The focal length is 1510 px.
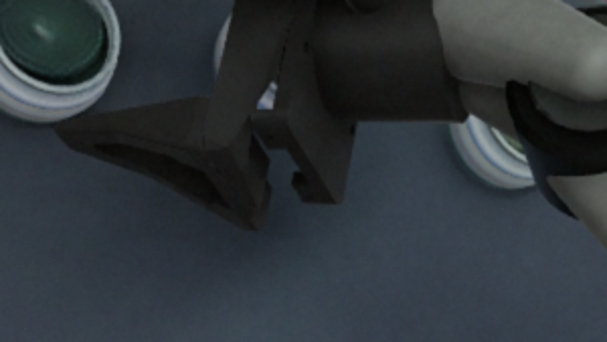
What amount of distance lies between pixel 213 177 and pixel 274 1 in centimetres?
6.3

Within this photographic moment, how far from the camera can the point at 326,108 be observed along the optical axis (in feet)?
1.73

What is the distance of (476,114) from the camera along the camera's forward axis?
52.7 cm

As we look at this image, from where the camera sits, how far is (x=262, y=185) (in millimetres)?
533

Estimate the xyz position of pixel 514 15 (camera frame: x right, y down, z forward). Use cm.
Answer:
(6.7, -4.9, 47.8)

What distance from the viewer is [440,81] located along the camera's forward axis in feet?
1.65

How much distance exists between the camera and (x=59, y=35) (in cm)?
63.1

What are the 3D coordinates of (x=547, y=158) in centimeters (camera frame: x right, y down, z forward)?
(7.6, -0.4, 47.2)

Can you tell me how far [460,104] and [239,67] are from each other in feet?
0.26

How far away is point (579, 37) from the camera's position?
0.46 m

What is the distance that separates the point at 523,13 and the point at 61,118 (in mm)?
236

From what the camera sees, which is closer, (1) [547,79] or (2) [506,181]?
(1) [547,79]

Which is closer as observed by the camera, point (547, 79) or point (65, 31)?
point (547, 79)

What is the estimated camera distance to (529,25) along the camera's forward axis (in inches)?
18.60

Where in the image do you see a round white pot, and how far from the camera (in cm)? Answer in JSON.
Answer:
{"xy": [51, 73], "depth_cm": 62.3}

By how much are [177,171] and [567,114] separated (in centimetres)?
15.5

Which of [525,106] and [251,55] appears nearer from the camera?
[525,106]

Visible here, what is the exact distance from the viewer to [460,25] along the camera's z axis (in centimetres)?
49.1
